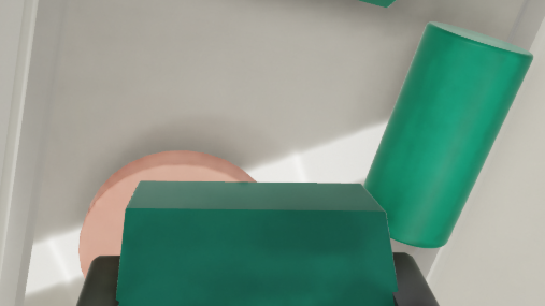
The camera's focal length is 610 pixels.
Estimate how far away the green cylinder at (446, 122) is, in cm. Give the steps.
True size ~ 6.1 cm
Edge pixels: (399, 241), (482, 34)
Apparent size = sqrt((482 - 399)**2 + (241 - 34)**2) = 223 px
Depth = focal length * true size / apparent size = 610 * 6.1 / 223 = 16.7 cm
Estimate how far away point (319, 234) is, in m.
0.090
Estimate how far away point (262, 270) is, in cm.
8.7
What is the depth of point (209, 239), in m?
0.090
